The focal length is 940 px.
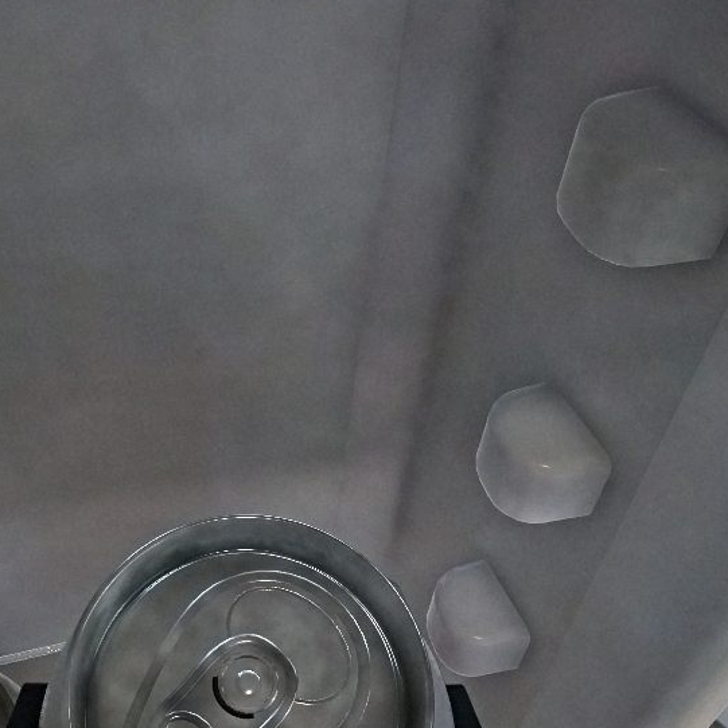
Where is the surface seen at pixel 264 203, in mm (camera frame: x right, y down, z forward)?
(-19, -30, 173)

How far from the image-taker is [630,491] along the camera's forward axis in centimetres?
16.5

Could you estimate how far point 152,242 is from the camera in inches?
6.74

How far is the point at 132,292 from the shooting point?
0.18m

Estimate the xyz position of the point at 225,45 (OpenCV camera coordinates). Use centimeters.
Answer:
(-2.2, -5.1, 14.5)

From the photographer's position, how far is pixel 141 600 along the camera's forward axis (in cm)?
15.4

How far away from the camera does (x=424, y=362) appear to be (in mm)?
218

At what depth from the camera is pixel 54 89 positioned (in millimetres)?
140

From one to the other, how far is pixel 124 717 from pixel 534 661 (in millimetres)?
103

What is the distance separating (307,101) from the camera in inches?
6.27

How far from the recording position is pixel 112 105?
0.15m

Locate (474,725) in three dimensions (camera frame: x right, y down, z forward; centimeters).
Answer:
(1.7, 5.9, 16.8)

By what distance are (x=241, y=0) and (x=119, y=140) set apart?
0.03m

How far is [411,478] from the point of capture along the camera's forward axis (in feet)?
0.82
